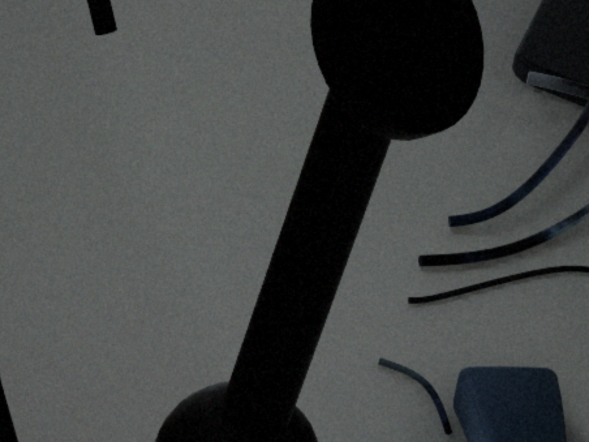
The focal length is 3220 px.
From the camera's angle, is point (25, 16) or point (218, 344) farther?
point (25, 16)

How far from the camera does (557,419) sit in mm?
1179

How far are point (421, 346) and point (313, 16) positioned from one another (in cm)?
75.9

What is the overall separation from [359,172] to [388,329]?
0.743 meters

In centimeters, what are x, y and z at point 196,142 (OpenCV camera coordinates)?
(-4.2, -3.3, 136.2)

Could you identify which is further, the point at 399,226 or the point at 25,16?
the point at 25,16

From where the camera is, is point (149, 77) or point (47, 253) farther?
point (149, 77)

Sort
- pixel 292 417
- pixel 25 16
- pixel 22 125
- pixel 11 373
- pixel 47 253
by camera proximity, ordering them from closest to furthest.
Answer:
pixel 292 417
pixel 11 373
pixel 47 253
pixel 22 125
pixel 25 16

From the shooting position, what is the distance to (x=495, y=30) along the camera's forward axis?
150.1 centimetres

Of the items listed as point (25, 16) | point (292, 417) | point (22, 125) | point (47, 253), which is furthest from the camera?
point (25, 16)

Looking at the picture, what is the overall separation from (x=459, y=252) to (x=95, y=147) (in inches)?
6.26

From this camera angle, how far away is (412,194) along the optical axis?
1351 millimetres

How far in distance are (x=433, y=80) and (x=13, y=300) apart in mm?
743

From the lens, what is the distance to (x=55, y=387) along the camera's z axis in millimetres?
1181

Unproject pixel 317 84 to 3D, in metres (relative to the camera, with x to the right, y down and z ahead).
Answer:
(0.010, -0.061, 1.426)

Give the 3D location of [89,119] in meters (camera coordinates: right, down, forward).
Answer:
(-0.087, -0.043, 1.365)

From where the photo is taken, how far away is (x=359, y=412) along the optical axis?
3.931 feet

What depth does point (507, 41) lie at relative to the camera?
1.494 metres

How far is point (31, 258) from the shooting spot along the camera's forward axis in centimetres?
125.8

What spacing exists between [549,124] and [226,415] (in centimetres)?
89.0

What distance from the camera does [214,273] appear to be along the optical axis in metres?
1.270

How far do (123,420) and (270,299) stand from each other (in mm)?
643

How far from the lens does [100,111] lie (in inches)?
54.05
